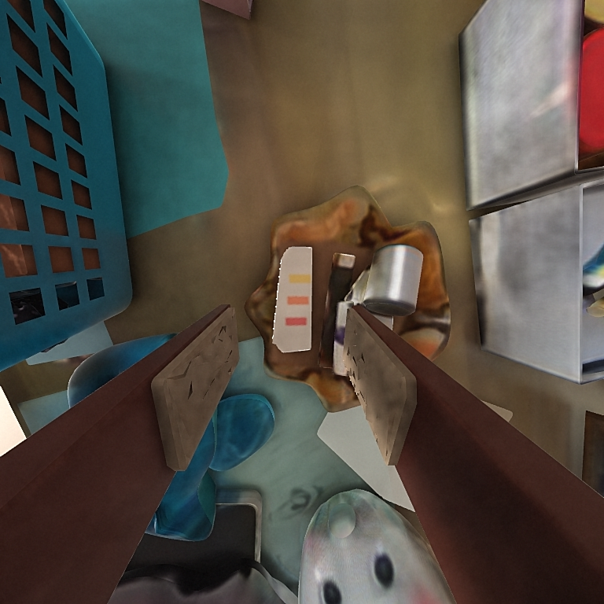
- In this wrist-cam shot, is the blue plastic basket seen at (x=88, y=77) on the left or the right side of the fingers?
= left
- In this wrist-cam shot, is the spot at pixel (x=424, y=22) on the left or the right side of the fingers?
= right
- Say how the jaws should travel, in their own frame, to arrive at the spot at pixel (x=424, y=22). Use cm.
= 10.1 right, 19.3 up and 12.7 forward
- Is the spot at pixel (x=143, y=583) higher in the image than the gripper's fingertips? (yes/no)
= no
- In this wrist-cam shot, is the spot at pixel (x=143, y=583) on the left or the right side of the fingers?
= left
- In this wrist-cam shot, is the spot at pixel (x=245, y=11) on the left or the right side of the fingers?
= left
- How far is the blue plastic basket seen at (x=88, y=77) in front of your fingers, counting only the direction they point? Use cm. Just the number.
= 8.0
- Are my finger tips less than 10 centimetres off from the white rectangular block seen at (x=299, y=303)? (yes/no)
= yes
